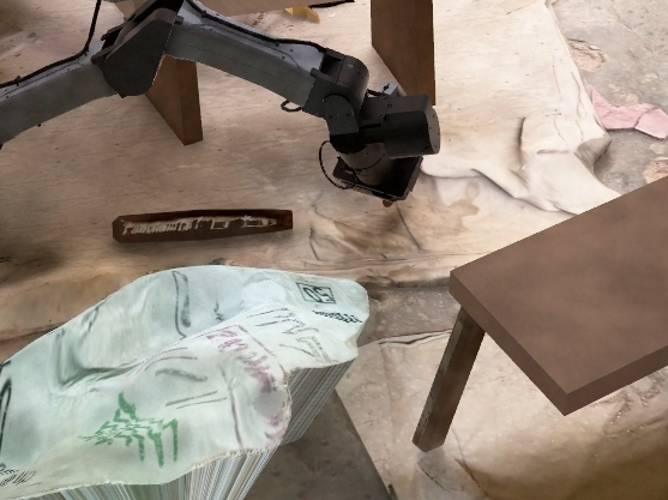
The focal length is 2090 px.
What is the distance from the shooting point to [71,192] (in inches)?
107.63

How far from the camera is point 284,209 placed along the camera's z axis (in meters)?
2.708

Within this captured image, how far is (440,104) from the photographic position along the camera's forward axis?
9.490ft

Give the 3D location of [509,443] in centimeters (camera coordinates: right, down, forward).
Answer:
(20.0, 22.0, 237.9)

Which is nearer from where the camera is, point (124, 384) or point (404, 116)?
point (124, 384)

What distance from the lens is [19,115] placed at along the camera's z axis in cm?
259.7

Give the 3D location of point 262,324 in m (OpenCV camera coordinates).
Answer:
(-0.080, 0.083, 2.321)

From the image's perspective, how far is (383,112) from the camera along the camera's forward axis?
8.226 feet

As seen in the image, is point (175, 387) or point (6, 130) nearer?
point (175, 387)

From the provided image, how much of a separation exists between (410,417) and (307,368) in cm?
20.8

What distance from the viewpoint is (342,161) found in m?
2.643

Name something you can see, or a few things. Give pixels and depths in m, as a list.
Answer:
- flat pink scrap (630, 116): 2.894 m
- light green sack (113, 435): 2.211 m
- dark brown stick (157, 233): 2.636 m

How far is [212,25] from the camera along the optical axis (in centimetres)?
247.6

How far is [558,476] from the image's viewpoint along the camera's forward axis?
92.02 inches

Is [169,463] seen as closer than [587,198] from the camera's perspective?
Yes

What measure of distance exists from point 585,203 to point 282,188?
39.7 centimetres

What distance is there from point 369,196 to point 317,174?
3.12 inches

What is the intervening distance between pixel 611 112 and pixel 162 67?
625 millimetres
